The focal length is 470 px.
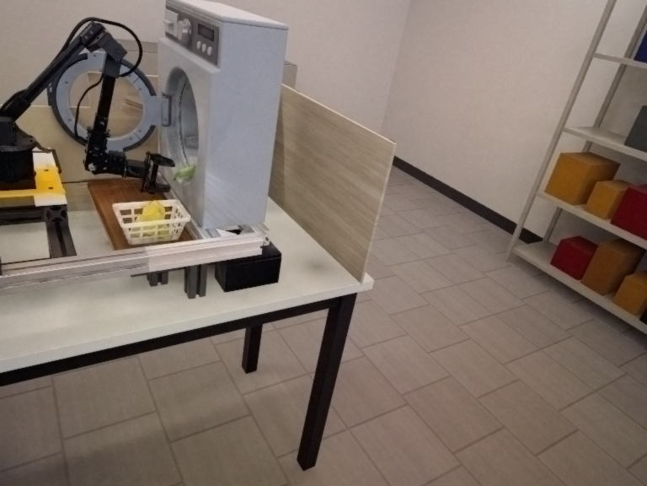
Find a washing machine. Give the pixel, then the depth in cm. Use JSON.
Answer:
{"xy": [233, 43], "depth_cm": 88.6}

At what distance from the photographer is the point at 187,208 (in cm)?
112.7

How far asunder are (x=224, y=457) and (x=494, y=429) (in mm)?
1068

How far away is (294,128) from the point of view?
1.39 m

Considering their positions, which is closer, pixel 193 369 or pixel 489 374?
pixel 193 369

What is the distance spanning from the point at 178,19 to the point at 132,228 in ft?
1.56

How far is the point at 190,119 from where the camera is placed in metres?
1.22

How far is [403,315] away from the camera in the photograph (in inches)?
97.30

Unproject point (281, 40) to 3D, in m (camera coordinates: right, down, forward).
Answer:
(-0.083, -0.404, 0.932)

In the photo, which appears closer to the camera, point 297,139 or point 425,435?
point 297,139

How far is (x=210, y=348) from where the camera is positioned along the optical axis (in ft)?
6.61

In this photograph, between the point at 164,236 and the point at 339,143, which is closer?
the point at 164,236

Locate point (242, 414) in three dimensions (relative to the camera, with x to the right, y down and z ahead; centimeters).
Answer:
(-30.3, 63.8, 173.7)

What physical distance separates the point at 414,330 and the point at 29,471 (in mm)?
1678

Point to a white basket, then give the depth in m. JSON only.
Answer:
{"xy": [135, 241], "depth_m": 1.029}

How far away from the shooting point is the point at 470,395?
6.656 ft

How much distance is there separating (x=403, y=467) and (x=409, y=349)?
2.155ft

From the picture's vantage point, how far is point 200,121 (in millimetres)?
974

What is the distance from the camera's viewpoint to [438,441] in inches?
70.09
